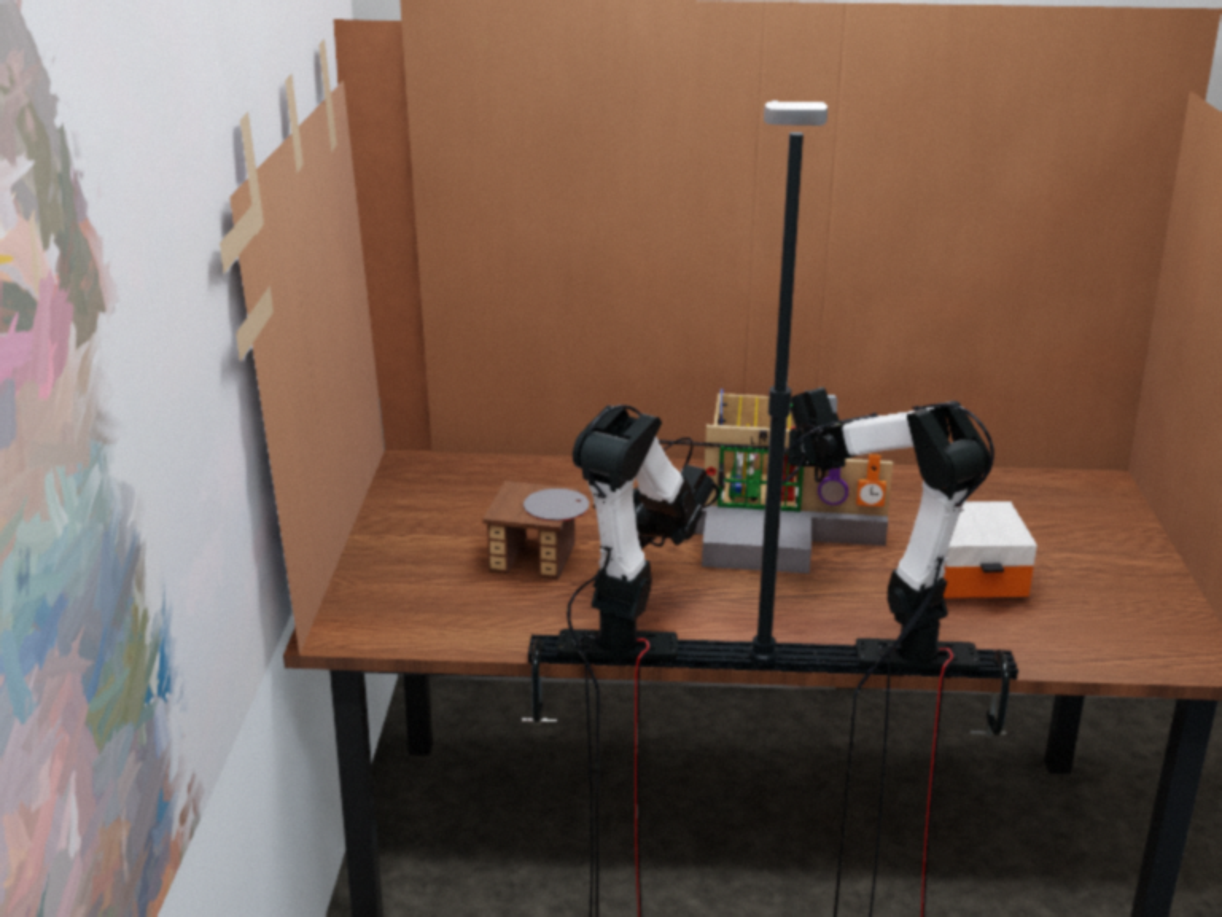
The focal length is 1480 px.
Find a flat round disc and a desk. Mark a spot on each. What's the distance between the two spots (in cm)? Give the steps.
Flat round disc: at (556, 499), depth ≈ 275.3 cm
Desk: at (502, 513), depth ≈ 270.9 cm
Offset across the image ≈ 10.0 cm
Depth offset = 275.3 - 270.9 = 4.4 cm
Total distance = √(offset across the image² + depth offset²) = √(10.0² + 4.4²) = 10.9 cm
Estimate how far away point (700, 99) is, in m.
2.85
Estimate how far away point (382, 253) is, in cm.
304.2
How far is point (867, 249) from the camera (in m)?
2.97
